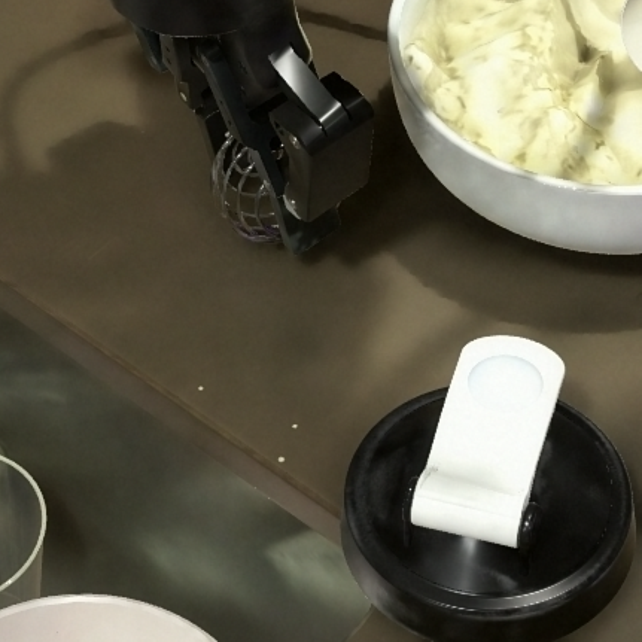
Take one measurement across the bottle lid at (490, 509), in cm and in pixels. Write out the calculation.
Real size ≈ 9.7 cm
Edges: (400, 405), (588, 621)
Size in the image = √((588 − 400)² + (621 − 405)²) = 286 px
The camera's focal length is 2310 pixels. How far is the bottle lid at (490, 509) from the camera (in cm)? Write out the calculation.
Depth = focal length × real size / size in the image = 2310 × 9.7 / 286 = 78.3 cm
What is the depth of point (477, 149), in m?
0.800
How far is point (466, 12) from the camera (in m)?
0.882
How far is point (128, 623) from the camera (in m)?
0.895
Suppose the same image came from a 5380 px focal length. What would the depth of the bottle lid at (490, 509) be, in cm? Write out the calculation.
Depth = focal length × real size / size in the image = 5380 × 9.7 / 286 = 182.5 cm
